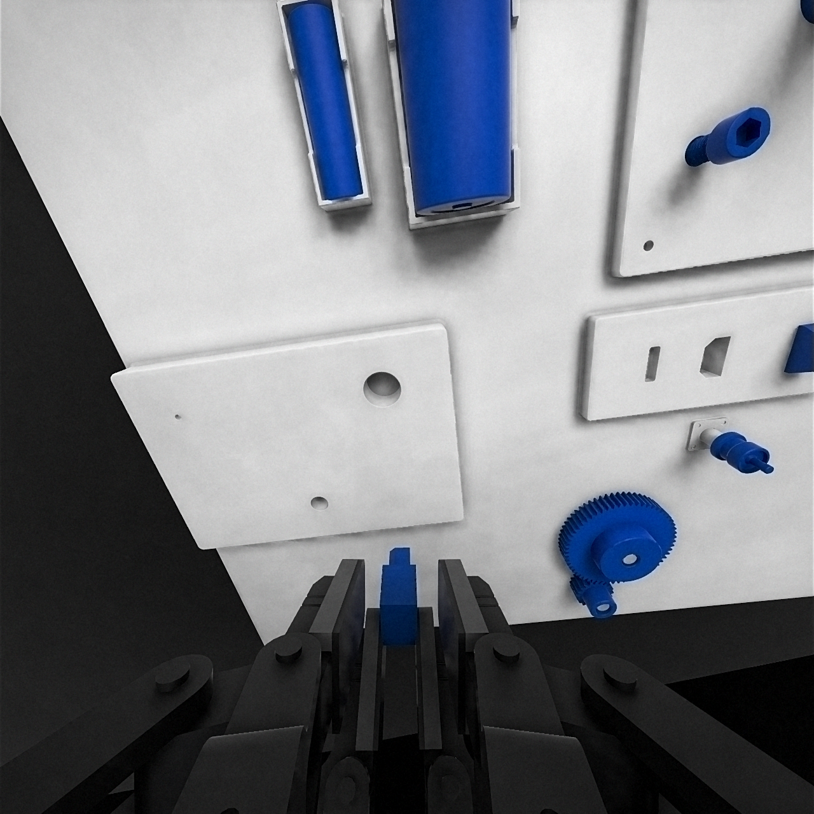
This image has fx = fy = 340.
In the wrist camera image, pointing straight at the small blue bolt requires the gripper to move up.
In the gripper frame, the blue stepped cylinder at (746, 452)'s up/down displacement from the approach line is 1.5 inches up.
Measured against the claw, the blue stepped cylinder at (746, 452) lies right.
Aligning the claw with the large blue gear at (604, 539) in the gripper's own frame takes 4.4 inches right and 0.6 inches down.
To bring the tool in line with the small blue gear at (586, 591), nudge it right.
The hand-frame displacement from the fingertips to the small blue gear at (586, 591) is 4.4 inches right, 2.2 inches down and 4.1 inches forward.
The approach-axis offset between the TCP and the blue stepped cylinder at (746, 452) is 1.9 inches.
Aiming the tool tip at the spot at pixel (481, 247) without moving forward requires 1.3 inches right and 4.9 inches up.
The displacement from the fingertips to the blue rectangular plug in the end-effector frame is 0.0 inches left, 0.6 inches down and 0.4 inches forward.
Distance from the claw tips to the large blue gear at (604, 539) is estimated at 5.5 inches.
